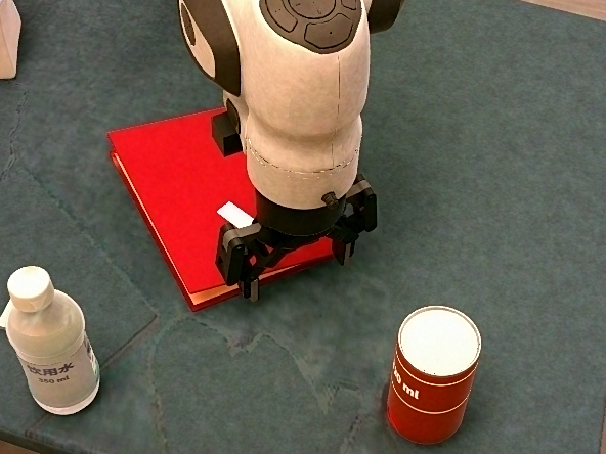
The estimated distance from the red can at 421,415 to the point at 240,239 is 8.1 inches.
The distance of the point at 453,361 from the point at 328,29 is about 10.8 inches.
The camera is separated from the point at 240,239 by 33.7 inches.
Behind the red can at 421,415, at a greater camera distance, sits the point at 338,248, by 5.2 inches.
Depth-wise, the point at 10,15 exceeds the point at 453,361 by 14.0 inches.
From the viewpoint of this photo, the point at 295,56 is 26.7 inches away.
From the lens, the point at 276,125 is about 28.7 inches away.
